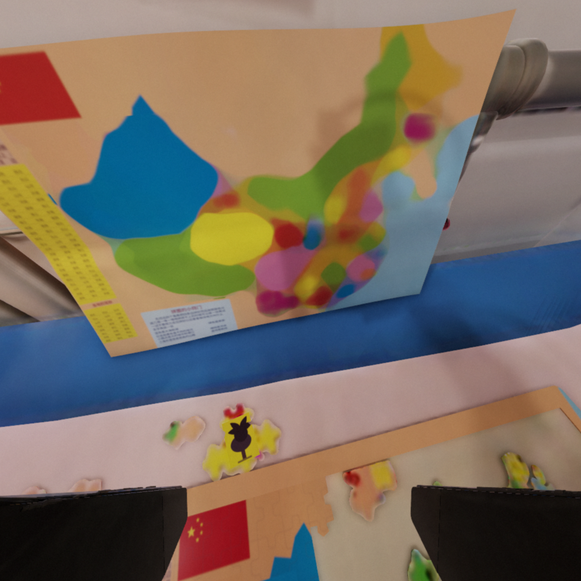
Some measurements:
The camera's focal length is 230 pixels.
### How far away does the map reference poster near x=94, y=141 sit from the point where this was shot in m? No need to be exact. Format: JSON
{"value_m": 0.17}

### What depth does the camera see point x=417, y=157 at in m? No need to be exact. Format: JSON
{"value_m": 0.21}

### Which is closest to the camera between point x=455, y=422 and point x=222, y=125? Format: JSON
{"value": "point x=222, y=125"}

### What's the camera depth reading for point x=114, y=339 in m? No need to be exact. Format: JSON
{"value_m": 0.26}

### Which lies at the greater depth: point x=104, y=318 or point x=114, y=138? Format: JSON
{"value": "point x=104, y=318"}

### Find the depth of point x=580, y=58. (Unit: m) No need to be exact. Format: JSON
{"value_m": 0.19}

